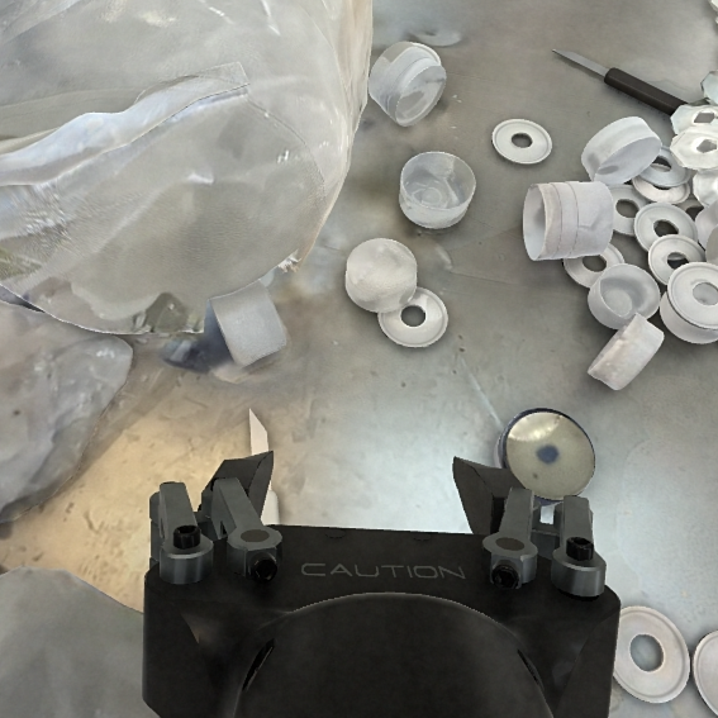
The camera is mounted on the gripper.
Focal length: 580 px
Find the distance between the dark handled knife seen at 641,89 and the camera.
Approximately 0.548 m.
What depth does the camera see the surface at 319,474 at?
Looks like 0.396 m.
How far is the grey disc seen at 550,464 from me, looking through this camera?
0.373 m, roughly.
